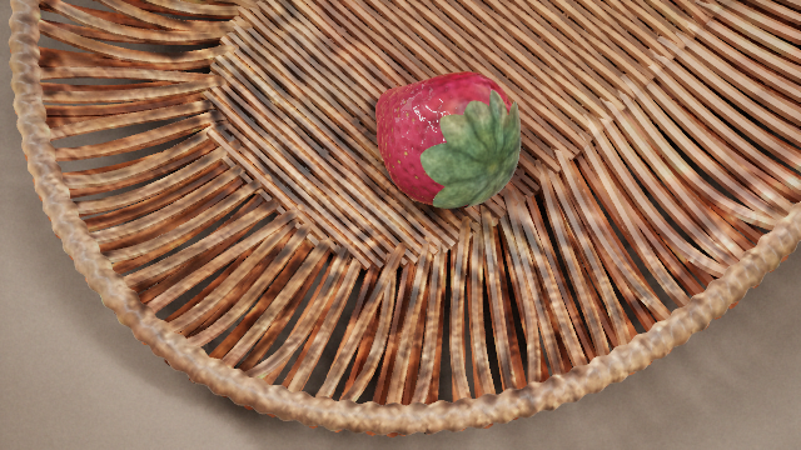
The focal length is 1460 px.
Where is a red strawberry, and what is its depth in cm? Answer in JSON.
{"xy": [433, 156], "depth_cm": 32.8}
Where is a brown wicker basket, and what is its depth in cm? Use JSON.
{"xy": [288, 56], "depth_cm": 36.9}
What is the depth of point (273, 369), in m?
0.333
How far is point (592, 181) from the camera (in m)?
0.353
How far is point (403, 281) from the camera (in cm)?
35.0
